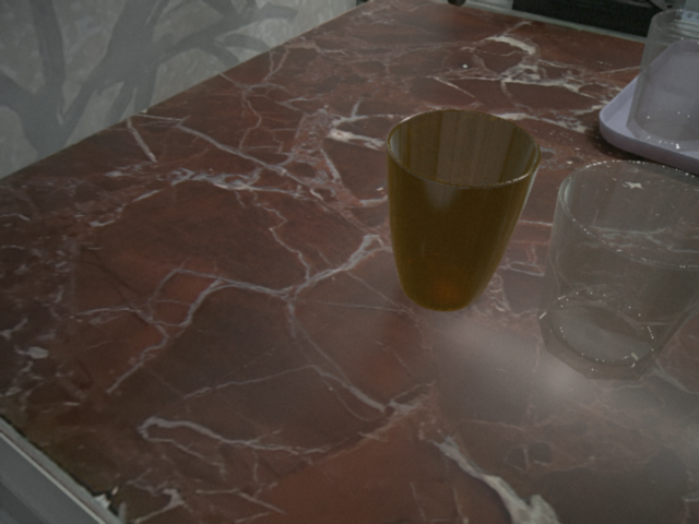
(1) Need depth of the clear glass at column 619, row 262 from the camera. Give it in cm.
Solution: In this image, the depth of the clear glass at column 619, row 262 is roughly 23.9 centimetres.
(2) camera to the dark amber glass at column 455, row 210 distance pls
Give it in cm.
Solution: The distance between the lens and the dark amber glass at column 455, row 210 is 26.8 centimetres.
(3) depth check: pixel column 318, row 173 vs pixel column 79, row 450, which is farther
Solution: Of pixel column 318, row 173 and pixel column 79, row 450, the more distant from the viewpoint is pixel column 318, row 173.
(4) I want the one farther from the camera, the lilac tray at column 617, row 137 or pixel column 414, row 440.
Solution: Measured from the camera, the farther of the lilac tray at column 617, row 137 and pixel column 414, row 440 is the lilac tray at column 617, row 137.
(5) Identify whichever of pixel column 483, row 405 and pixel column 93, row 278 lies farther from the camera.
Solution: For pixel column 483, row 405 versus pixel column 93, row 278, the deeper object is pixel column 93, row 278.
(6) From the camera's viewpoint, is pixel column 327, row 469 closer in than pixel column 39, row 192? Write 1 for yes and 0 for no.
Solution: 1
